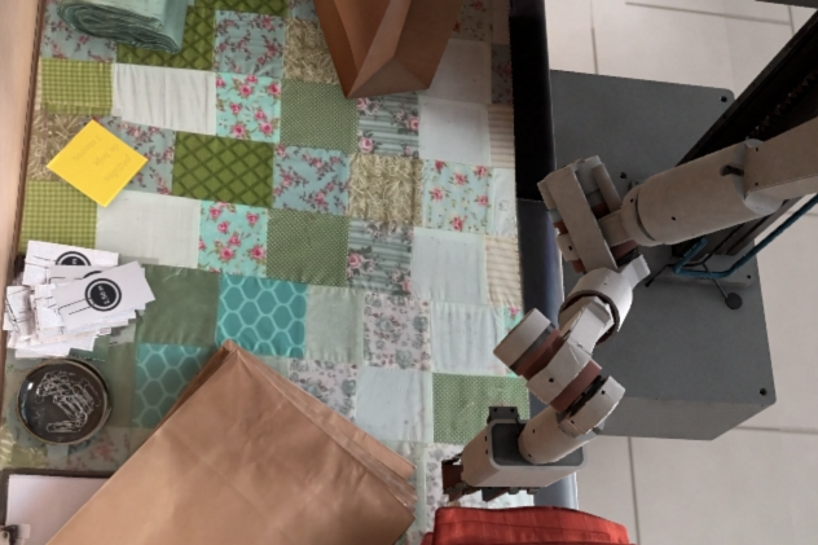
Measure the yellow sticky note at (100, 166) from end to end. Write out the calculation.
True size ~ 7.8 cm
Edge pixels: (68, 142), (126, 185)
Size in the image = sqrt((126 - 68)**2 + (185 - 142)**2) = 72 px
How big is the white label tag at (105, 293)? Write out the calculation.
True size ~ 9.3 cm
Edge pixels: (58, 310), (146, 280)
Size in the image = sqrt((146 - 58)**2 + (310 - 280)**2) = 93 px
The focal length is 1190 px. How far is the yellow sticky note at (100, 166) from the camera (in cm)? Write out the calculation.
Distance from the camera = focal length * true size / size in the image = 1190 * 7.8 / 72 = 128.9 cm
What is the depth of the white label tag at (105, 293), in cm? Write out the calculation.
Distance from the camera = focal length * true size / size in the image = 1190 * 9.3 / 93 = 119.0 cm
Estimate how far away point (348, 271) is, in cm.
129.0
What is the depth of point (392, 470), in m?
1.200
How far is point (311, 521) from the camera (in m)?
1.126
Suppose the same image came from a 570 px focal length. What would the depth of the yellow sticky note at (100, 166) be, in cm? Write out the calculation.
Distance from the camera = focal length * true size / size in the image = 570 * 7.8 / 72 = 61.8 cm
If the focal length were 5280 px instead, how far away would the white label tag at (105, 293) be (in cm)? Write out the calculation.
Distance from the camera = focal length * true size / size in the image = 5280 * 9.3 / 93 = 528.0 cm
